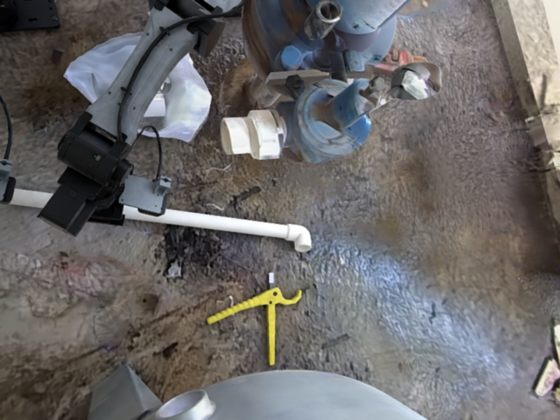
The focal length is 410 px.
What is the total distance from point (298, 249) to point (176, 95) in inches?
16.32

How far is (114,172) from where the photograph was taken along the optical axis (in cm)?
54.0

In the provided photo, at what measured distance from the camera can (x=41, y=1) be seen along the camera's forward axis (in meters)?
0.799

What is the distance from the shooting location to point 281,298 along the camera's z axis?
35.21 inches

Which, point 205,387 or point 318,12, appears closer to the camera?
point 318,12

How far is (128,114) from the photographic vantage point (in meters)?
0.532

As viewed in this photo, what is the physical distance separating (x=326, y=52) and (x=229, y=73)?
38.8 cm

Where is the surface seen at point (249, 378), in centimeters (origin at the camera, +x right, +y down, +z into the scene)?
(-4.8, 26.8, 65.3)

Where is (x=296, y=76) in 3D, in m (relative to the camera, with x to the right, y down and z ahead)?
(0.020, -0.163, 0.497)

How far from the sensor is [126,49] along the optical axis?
0.787 m

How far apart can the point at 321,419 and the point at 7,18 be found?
0.858 meters

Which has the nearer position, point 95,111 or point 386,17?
point 386,17

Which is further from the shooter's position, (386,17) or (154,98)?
(154,98)

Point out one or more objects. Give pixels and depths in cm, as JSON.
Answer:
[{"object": "pump", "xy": [324, 72], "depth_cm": 52.3}, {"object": "yellow pipe cutter", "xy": [268, 297], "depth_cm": 88.6}, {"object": "white pvc pipe", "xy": [303, 237], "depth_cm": 89.1}]

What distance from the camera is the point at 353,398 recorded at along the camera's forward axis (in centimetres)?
57.7

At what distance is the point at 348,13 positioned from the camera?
45.0 cm

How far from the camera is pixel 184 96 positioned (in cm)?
81.5

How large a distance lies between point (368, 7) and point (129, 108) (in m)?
0.317
